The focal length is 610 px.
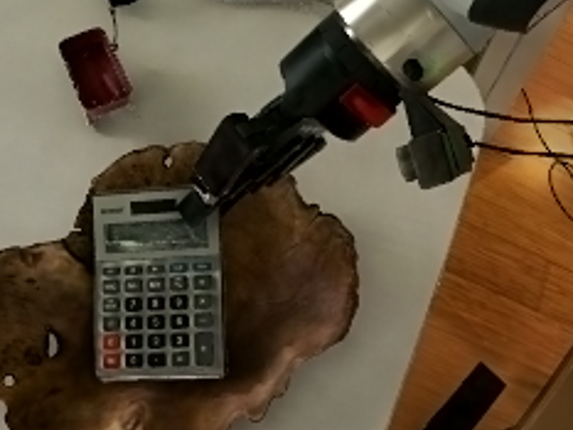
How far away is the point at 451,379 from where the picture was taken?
3.953ft

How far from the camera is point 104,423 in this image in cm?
41.5

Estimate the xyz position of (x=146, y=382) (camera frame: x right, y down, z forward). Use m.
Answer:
(-0.107, 0.125, 0.440)

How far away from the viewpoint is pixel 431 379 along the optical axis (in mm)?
1203

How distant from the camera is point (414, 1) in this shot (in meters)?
0.331

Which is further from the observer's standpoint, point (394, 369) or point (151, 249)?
point (394, 369)

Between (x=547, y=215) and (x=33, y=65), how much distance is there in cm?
122.4

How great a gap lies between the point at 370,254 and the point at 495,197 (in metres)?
0.986

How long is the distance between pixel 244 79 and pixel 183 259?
239 mm

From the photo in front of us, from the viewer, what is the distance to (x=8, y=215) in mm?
521

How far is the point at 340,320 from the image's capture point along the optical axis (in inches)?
17.92

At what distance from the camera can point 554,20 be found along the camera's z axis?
3.590 ft

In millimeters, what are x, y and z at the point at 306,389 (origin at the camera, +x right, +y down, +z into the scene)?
(16, 139, 471)

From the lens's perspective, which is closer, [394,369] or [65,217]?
[394,369]

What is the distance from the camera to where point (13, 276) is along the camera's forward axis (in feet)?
1.458

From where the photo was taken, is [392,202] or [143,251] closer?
[143,251]

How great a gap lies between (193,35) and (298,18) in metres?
0.120
